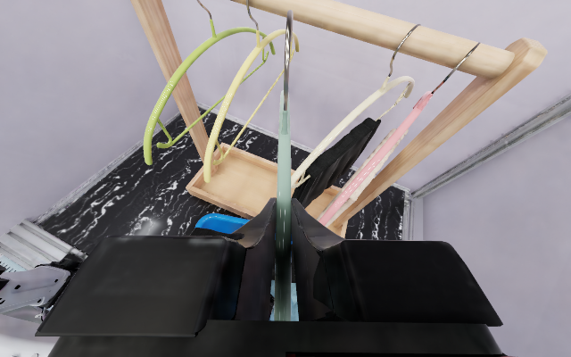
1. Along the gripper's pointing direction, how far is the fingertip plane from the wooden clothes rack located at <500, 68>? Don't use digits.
Fourteen centimetres
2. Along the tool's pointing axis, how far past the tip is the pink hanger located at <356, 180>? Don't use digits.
Eight centimetres
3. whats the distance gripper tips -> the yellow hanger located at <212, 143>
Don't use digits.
Nineteen centimetres
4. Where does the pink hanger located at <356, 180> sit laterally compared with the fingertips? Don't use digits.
Ten centimetres right
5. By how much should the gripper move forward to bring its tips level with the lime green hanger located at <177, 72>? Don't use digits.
Twenty-two centimetres
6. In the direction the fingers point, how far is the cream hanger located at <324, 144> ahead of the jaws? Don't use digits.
Thirteen centimetres
